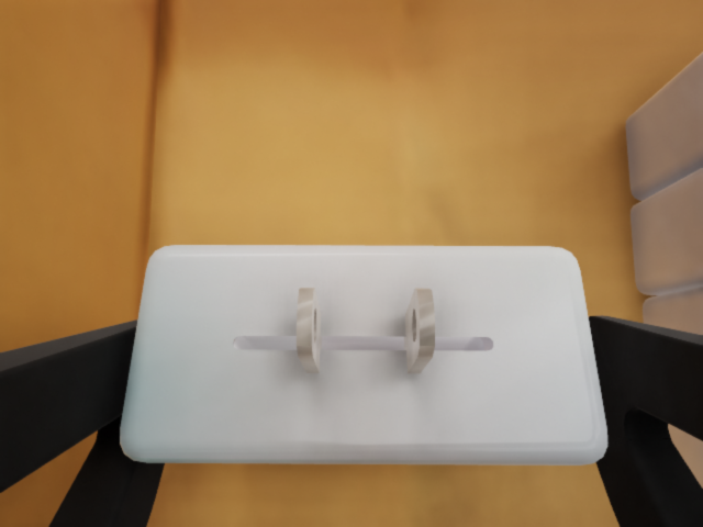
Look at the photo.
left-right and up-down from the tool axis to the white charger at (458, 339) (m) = right 0.018; down 0.011
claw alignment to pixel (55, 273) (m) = left 0.053; up 0.009
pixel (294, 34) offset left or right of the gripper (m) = left 0.019
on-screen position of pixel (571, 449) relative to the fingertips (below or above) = below
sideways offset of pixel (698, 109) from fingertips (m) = right 0.065
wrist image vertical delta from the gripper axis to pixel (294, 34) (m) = up 0.047
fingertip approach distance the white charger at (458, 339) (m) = 0.022
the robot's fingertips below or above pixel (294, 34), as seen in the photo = below
